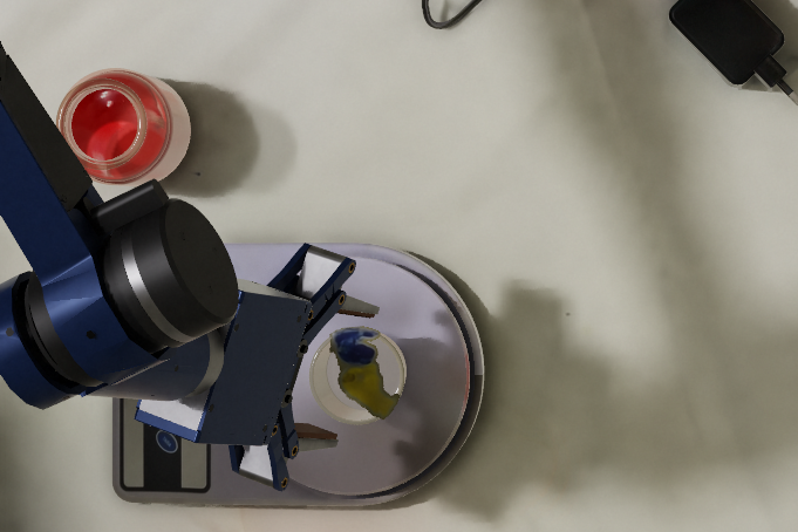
I want to know how far the black power adapter is from the camera.
Answer: About 1.65 meters.
Would the clear plastic cup go between two walls 0.026 meters apart? Answer yes or no.
Answer: No.
Report the point-to-point distance between the black power adapter @ (744,34) and the clear plastic cup @ (368,377).
Answer: About 0.30 meters.
